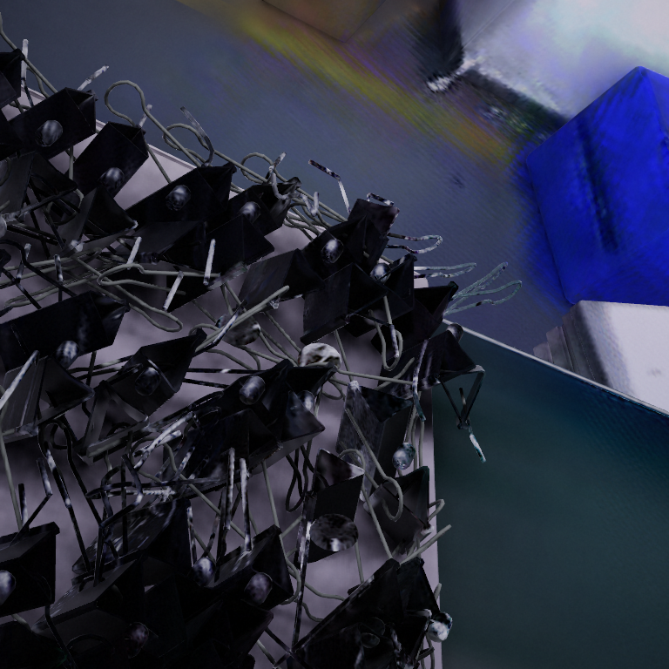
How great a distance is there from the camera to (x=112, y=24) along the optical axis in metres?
1.92

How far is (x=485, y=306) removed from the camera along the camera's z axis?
2100 mm

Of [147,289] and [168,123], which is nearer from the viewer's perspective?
[147,289]

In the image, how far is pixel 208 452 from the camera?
609 millimetres

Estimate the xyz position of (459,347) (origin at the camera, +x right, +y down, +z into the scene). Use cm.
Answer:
(6.4, 0.6, 71.5)

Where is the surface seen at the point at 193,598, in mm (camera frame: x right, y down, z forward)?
(-56, 106, 560)

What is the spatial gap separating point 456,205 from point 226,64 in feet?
1.39

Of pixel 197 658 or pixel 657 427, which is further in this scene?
pixel 657 427

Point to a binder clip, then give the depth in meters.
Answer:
(380,435), 0.662 meters

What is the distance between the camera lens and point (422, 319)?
0.72 metres

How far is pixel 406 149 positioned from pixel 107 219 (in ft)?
5.16

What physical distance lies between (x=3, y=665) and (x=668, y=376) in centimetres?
82.1

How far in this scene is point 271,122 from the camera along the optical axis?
2015 mm

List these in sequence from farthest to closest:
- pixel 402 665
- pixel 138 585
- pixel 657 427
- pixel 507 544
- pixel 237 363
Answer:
pixel 657 427 → pixel 507 544 → pixel 237 363 → pixel 402 665 → pixel 138 585

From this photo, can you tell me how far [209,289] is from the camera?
2.168ft

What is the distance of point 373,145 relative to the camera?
83.91 inches

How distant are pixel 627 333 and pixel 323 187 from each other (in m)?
0.89

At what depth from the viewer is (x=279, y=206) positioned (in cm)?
70.1
